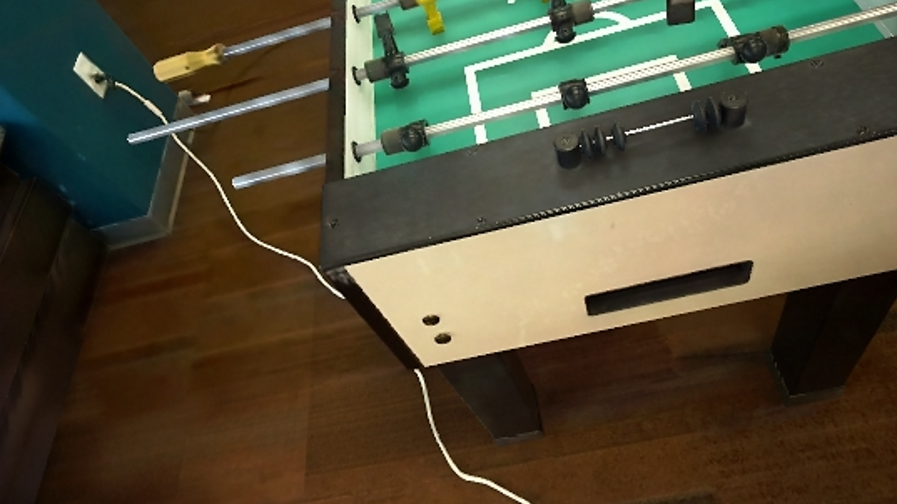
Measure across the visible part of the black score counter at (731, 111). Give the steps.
Physical size: about 4.0 cm
Edges: (729, 130), (735, 90)
Size in pixels = sqrt((735 - 729)^2 + (130 - 90)^2) = 40 px
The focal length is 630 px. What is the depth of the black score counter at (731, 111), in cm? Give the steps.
Distance from the camera = focal length * physical size / size in pixels = 630 * 4.0 / 40 = 63.0 cm
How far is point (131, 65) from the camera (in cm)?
204.1
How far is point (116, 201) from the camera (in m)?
1.881
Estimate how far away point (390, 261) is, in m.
0.670
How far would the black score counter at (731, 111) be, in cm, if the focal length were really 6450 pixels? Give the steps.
Distance from the camera = focal length * physical size / size in pixels = 6450 * 4.0 / 40 = 645.0 cm
